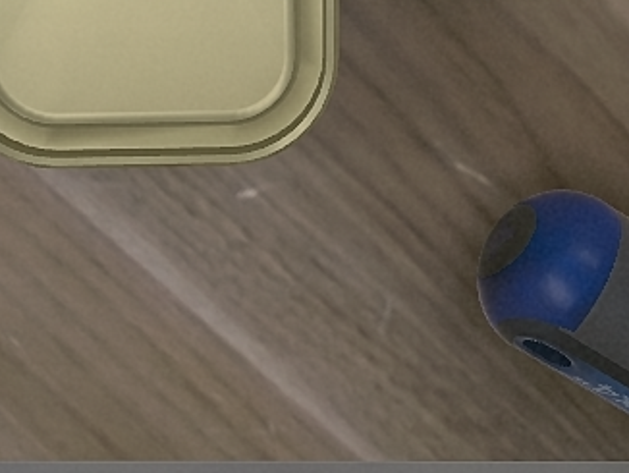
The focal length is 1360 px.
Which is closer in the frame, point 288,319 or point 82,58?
point 82,58

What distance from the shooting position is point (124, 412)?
29.9cm

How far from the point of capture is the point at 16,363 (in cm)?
29.4

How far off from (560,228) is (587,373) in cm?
3.0

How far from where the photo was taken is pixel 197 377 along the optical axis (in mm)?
297

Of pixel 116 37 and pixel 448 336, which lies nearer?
pixel 116 37

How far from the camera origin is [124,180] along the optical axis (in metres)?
0.280

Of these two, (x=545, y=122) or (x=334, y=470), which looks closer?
(x=334, y=470)

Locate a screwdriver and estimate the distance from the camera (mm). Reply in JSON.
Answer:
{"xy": [581, 290], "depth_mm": 255}

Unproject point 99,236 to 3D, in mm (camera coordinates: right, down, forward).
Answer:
(-45, 0, 284)

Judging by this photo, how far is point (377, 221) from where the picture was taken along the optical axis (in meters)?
0.286

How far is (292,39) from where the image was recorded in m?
0.190

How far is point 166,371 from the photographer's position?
0.972 ft

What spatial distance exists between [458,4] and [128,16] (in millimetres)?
99

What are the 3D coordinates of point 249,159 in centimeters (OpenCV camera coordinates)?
(-0.9, -1.1, 19.3)

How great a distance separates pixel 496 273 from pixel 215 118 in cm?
8.9

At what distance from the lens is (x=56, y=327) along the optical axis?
29.1 cm
